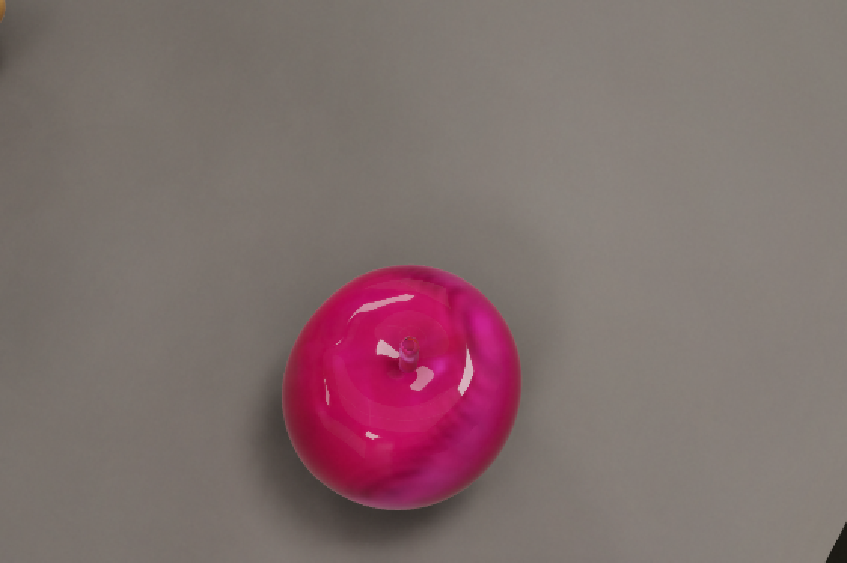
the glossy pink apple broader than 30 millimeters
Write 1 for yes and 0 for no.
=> 1
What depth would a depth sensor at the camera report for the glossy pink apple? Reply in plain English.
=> The range from the camera to the glossy pink apple is 341 millimeters.
